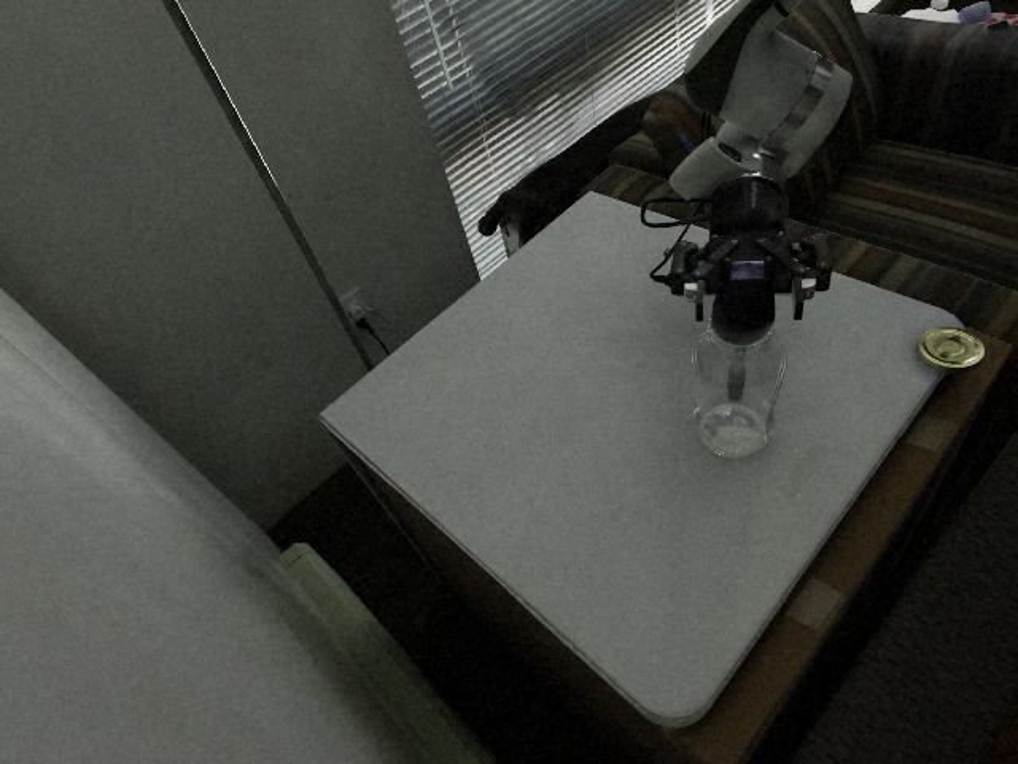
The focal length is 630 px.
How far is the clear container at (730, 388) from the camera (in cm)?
60.8
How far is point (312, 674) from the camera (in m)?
0.672
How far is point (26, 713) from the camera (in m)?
0.216
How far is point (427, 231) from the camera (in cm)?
138.9
